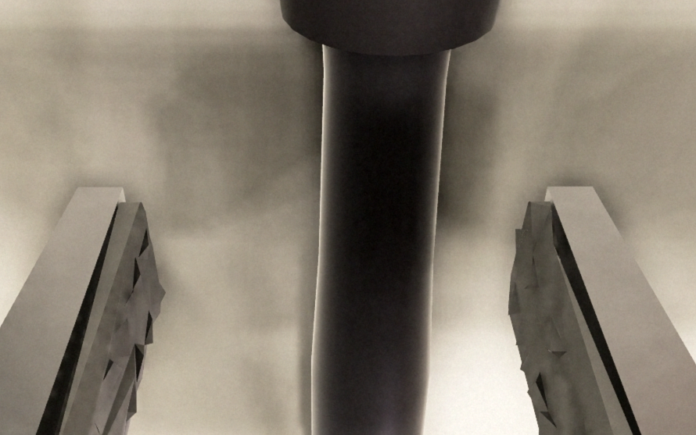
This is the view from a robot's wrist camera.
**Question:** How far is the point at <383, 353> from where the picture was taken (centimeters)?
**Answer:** It's 8.2 cm away.

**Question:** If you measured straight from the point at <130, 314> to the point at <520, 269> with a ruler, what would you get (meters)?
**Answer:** I get 0.038 m.

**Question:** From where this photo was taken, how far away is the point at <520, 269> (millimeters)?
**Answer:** About 79 mm from the camera.

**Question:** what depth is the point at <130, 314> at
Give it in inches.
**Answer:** It's about 2.7 in away.

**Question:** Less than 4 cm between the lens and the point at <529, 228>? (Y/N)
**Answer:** N

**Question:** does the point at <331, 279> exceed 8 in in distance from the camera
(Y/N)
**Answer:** N

